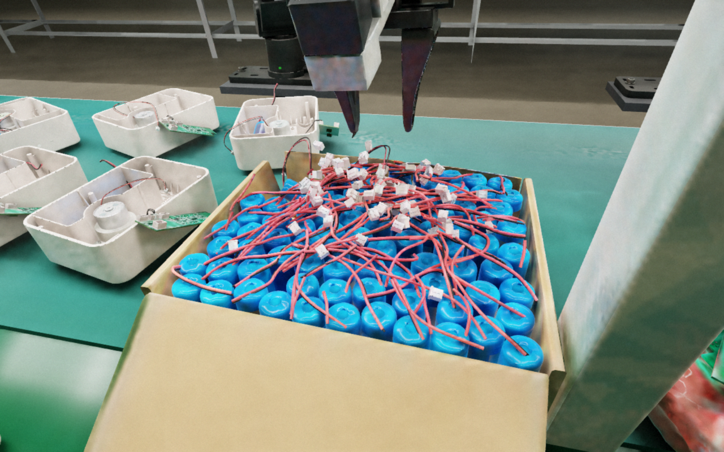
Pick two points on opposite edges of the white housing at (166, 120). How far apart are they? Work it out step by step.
Real span ~ 14.2 cm
Edges: (103, 140), (215, 106)
Span in the image = sqrt((215 - 103)**2 + (140 - 106)**2) = 117 px
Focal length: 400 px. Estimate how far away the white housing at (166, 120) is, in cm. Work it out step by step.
Depth = focal length * real span / span in the image = 400 * 14.2 / 117 = 48.5 cm
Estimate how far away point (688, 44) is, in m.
0.114
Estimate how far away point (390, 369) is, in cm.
18.2
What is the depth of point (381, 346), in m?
0.187
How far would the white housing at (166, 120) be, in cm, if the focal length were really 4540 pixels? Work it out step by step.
Depth = focal length * real span / span in the image = 4540 * 14.2 / 117 = 551.0 cm
